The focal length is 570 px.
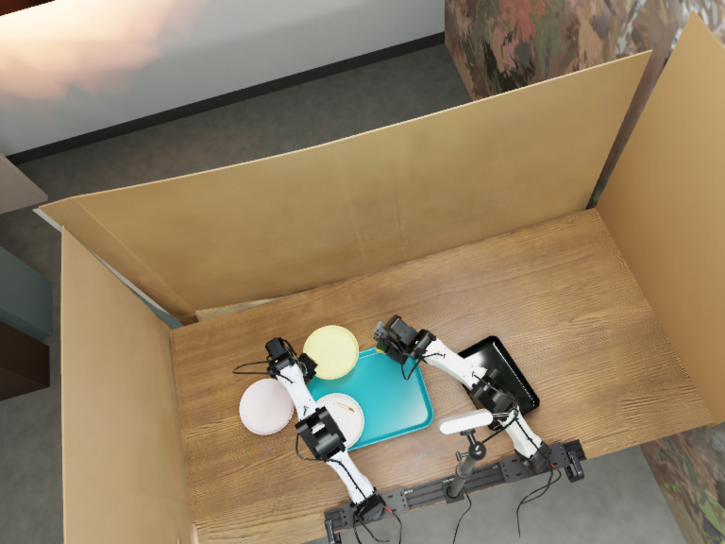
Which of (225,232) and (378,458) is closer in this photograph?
(225,232)

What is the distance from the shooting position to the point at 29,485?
2.625 metres

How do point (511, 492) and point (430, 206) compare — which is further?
point (511, 492)

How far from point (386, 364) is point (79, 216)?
1.027 metres

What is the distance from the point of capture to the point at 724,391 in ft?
5.366

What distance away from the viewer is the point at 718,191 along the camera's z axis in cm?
141.1

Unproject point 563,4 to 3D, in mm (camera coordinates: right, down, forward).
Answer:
(676, -902, 1934)

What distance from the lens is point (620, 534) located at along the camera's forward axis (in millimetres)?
2271

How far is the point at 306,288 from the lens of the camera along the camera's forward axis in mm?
2107

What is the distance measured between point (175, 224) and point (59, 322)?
5.819 feet

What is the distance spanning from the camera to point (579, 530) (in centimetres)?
229.4

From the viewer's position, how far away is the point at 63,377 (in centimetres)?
130.8

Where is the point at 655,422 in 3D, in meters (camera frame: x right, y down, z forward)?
(0.894, 0.459, 1.750)

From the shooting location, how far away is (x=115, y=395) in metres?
1.534

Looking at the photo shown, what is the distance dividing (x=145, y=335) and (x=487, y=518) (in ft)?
5.035

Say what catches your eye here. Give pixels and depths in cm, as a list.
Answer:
- pinkish white plate (267, 414): 189.5 cm

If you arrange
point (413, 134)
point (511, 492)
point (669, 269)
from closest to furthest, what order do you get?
point (413, 134), point (669, 269), point (511, 492)

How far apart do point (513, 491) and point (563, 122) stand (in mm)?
1547
